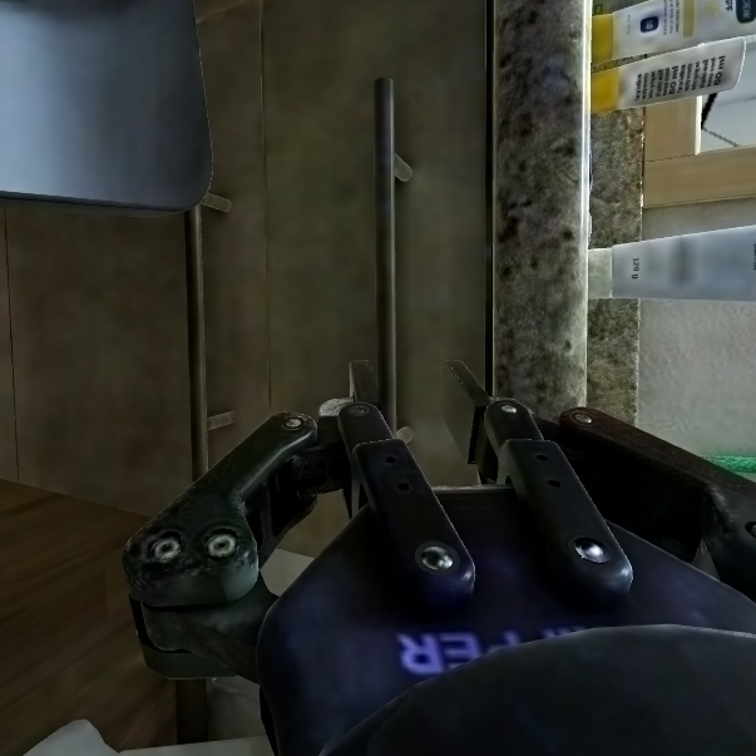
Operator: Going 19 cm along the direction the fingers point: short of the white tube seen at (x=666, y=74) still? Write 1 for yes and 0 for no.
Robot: 1
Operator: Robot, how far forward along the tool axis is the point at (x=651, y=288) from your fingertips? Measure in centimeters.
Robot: 14.7 cm
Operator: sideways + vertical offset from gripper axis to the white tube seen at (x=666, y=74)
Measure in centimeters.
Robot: right by 26.6 cm, up by 15.1 cm
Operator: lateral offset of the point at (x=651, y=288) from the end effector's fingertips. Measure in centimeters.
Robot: right by 19.6 cm
